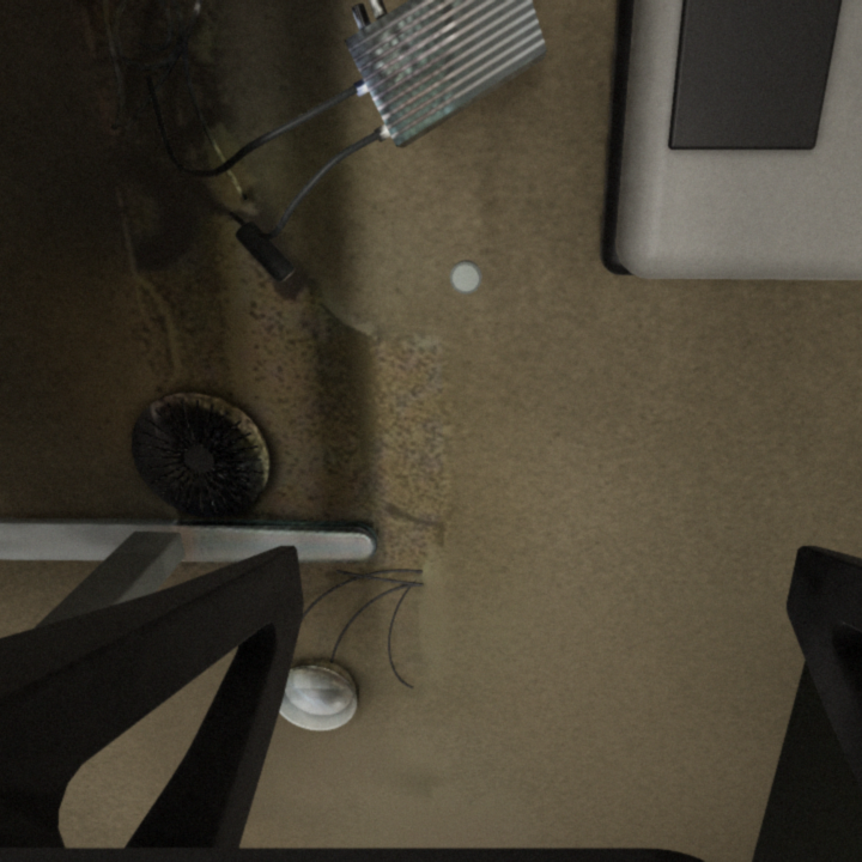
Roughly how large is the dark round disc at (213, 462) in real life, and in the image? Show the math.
True size ≈ 21.8 cm
Endpoints: (140, 414), (260, 494)
Size in the image = sqrt((260 - 140)^2 + (494 - 414)^2) = 144 px
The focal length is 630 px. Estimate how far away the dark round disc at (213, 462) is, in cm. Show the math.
Distance from the camera = focal length * true size / size in the image = 630 * 21.8 / 144 = 95.4 cm
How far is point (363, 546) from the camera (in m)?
1.043
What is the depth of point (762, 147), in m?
0.649
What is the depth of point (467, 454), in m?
1.010
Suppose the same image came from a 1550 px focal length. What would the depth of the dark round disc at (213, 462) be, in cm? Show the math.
Distance from the camera = focal length * true size / size in the image = 1550 * 21.8 / 144 = 234.7 cm
